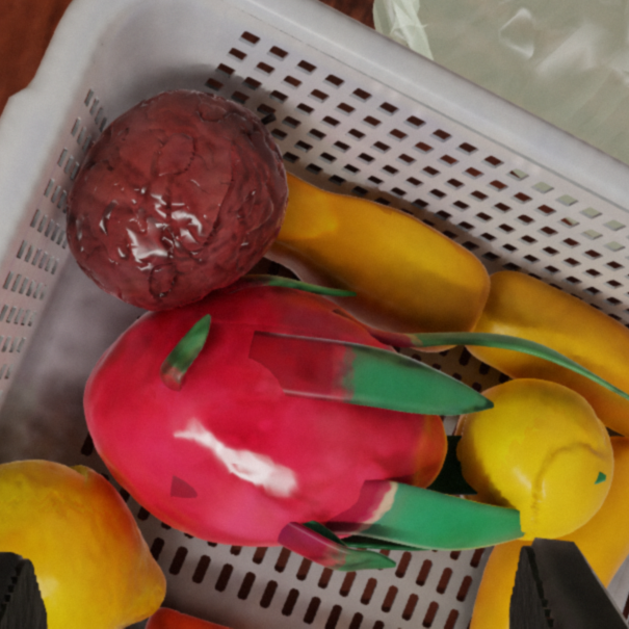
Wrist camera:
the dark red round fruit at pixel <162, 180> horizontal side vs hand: left
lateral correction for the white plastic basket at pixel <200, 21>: left
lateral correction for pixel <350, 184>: right
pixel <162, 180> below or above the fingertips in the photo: above
